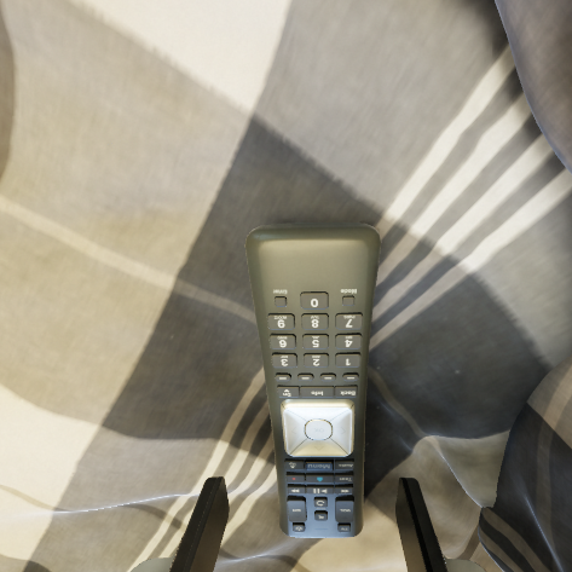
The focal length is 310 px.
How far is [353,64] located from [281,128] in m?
0.030

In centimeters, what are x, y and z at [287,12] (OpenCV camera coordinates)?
(0.2, -7.6, 10.0)

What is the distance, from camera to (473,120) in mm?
96

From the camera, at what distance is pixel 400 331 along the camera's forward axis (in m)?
0.142

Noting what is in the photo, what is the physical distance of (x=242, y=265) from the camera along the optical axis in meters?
0.150

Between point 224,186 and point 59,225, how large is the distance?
6.5 cm

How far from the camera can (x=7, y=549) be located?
0.672 feet

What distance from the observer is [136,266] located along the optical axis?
0.141 m

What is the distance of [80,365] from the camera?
0.467 ft

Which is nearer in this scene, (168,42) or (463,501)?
(168,42)

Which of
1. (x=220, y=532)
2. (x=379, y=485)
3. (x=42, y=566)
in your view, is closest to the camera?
(x=220, y=532)

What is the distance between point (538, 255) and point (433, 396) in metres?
0.075

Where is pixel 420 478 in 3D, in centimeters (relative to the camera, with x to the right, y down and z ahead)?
(7.9, 11.2, 16.1)

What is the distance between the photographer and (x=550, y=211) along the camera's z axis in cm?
9.1

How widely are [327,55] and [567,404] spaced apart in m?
0.128

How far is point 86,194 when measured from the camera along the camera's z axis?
13.2 cm

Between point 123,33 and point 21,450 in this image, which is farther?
point 21,450
